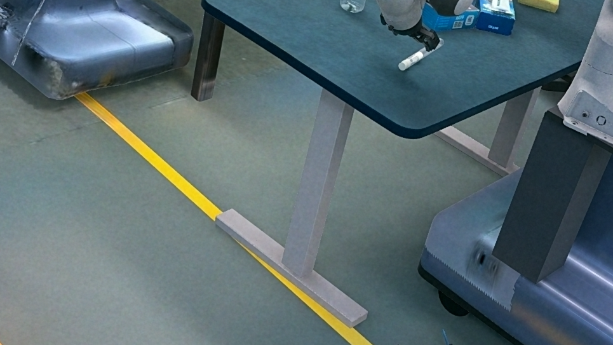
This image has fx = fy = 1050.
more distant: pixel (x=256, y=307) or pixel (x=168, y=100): pixel (x=168, y=100)
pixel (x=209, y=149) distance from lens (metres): 3.42
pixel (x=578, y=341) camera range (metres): 2.61
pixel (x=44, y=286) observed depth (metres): 2.73
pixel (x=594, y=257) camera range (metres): 2.74
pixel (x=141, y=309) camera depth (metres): 2.73
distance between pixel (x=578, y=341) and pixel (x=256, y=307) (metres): 0.84
